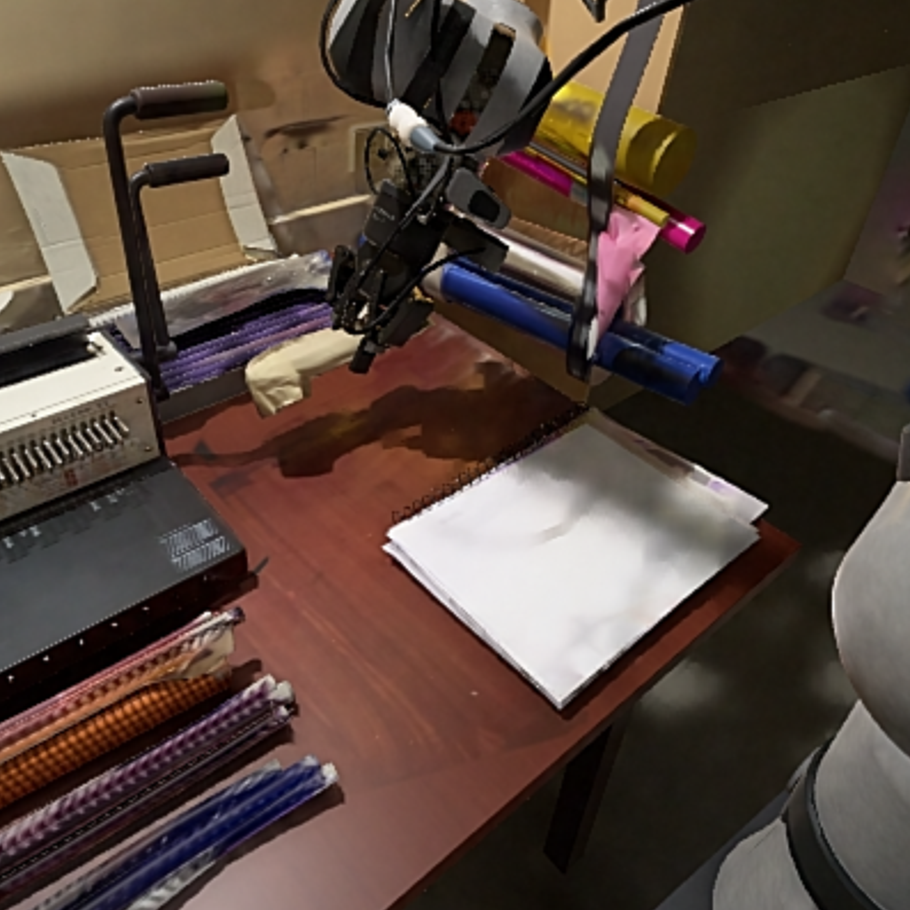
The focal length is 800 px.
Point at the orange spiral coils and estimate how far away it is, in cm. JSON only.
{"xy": [14, 755], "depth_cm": 51.2}
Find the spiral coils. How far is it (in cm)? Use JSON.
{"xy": [260, 707], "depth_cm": 57.2}
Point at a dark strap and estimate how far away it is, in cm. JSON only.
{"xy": [610, 120], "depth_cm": 89.0}
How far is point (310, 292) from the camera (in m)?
1.064
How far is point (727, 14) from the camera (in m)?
1.669
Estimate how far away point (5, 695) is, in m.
0.575
